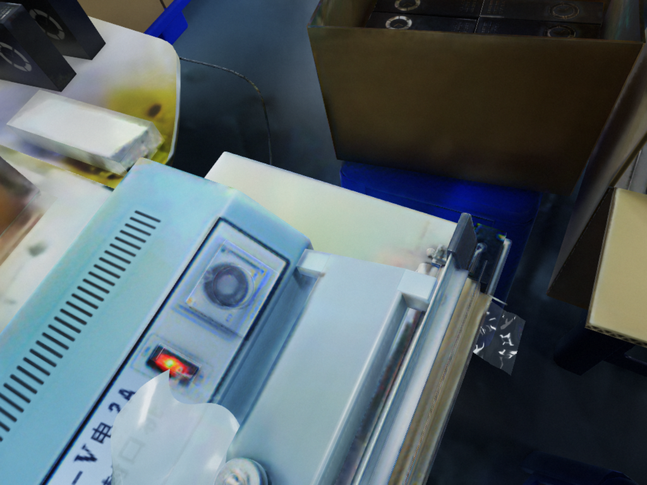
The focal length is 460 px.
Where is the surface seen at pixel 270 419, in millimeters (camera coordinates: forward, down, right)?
(285, 111, -33)

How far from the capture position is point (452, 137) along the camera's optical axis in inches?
23.49

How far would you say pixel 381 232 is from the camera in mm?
425

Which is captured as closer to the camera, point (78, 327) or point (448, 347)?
point (78, 327)

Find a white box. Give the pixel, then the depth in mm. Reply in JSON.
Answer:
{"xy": [120, 151], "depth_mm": 612}

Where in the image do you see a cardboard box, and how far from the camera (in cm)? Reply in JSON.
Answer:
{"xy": [419, 110], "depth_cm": 57.3}

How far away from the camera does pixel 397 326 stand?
30.2 cm

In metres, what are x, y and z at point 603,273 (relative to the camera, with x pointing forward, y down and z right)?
(0.353, 0.024, 0.217)

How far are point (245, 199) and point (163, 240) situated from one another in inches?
2.63

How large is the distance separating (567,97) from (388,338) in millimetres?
368

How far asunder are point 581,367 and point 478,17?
71.1 cm

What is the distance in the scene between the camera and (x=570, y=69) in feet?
1.516

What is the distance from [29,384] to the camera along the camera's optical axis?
0.294 meters

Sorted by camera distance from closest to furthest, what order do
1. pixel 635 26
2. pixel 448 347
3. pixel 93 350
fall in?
pixel 93 350 < pixel 448 347 < pixel 635 26

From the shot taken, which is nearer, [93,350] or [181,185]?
[93,350]

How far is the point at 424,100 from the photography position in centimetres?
55.7

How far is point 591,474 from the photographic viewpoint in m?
0.577

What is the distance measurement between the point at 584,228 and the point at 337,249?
0.913 ft

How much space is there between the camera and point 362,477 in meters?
0.246
